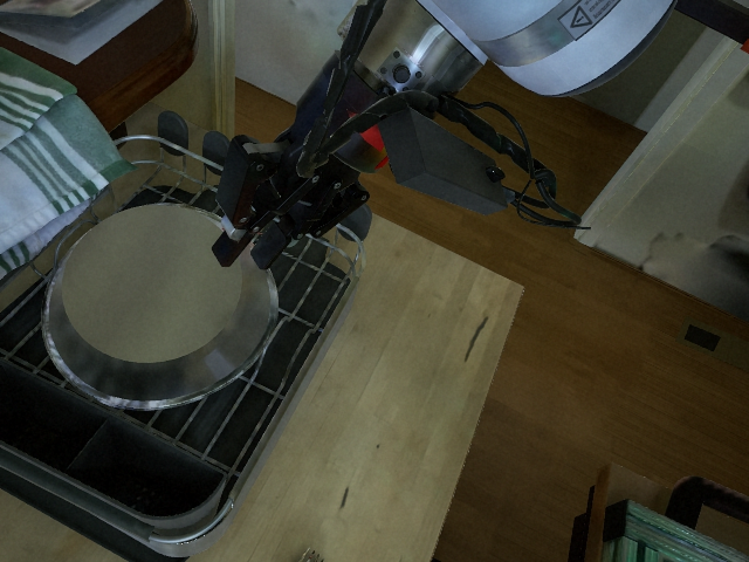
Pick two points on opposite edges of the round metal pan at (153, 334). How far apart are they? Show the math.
Physical size ≈ 19.8 cm
Edge pixels: (102, 221), (209, 394)
Size in pixels = √((209 − 102)² + (394 − 221)²) = 203 px
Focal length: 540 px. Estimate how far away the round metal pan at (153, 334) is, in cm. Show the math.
Distance = focal length × physical size ÷ size in pixels = 540 × 19.8 ÷ 203 = 52.7 cm
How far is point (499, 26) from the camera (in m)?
0.242
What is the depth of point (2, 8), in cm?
62.9
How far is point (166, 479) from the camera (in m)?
0.464
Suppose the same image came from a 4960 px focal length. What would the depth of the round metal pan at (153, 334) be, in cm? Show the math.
Distance = focal length × physical size ÷ size in pixels = 4960 × 19.8 ÷ 203 = 483.8 cm
